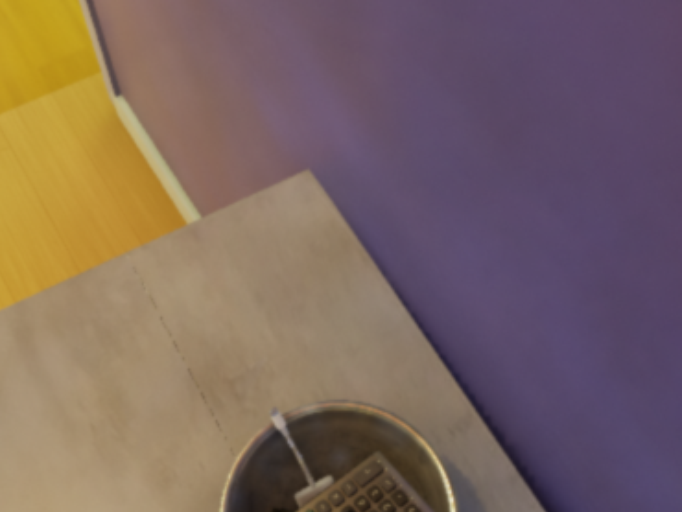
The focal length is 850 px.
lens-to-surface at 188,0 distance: 42 inches.
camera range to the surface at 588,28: 17 inches.
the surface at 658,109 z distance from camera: 17 inches.
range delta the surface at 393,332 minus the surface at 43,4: -50 inches.
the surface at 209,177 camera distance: 58 inches.
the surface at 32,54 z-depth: 81 inches.
